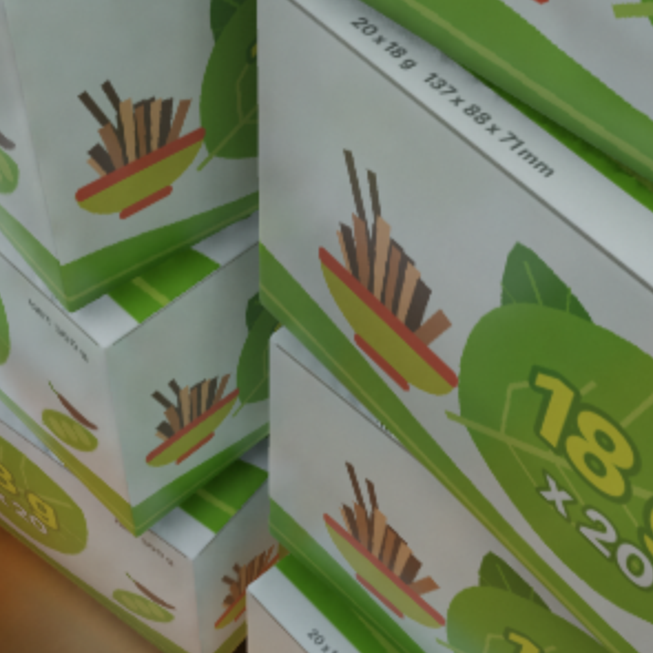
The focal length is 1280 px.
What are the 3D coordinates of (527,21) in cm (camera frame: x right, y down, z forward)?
(2.3, -3.5, 15.0)

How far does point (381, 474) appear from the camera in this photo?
225 mm

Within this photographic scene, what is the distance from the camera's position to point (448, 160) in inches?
6.34

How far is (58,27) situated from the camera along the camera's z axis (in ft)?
0.605

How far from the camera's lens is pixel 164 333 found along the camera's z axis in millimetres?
238

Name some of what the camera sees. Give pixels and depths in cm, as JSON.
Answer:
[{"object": "white green product box", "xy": [120, 392], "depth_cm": 23.9}]

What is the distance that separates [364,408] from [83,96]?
6.9 cm

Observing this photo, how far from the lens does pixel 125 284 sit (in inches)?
9.25

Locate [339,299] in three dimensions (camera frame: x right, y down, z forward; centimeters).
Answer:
(0.2, -0.4, 20.4)

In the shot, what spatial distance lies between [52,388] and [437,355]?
10.6cm

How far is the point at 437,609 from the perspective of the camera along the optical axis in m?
0.240

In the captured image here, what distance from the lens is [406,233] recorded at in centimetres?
17.7

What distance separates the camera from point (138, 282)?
0.772 feet
